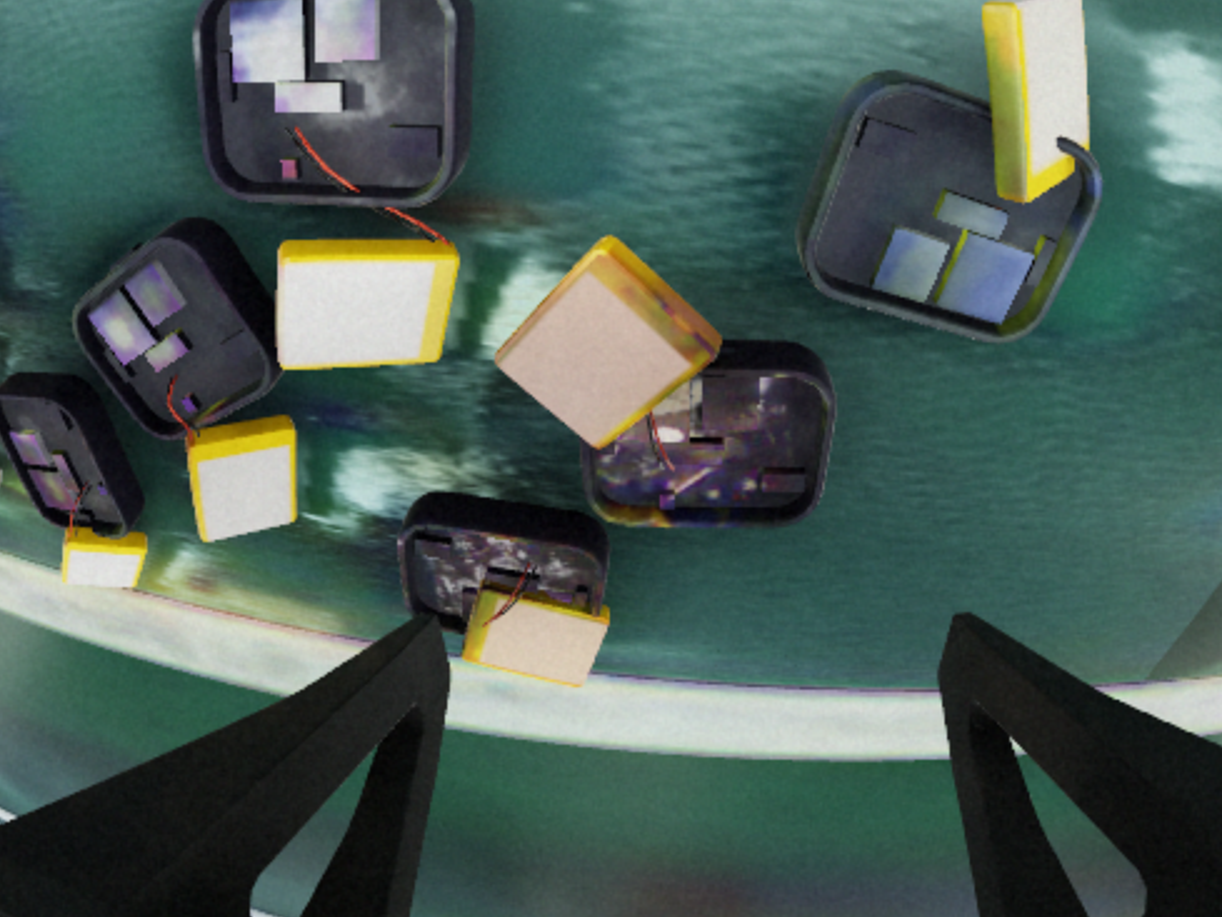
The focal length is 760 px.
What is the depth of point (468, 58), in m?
0.112
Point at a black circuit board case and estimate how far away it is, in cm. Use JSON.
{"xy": [518, 600], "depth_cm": 17.7}
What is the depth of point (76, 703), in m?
0.274
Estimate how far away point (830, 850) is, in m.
0.306
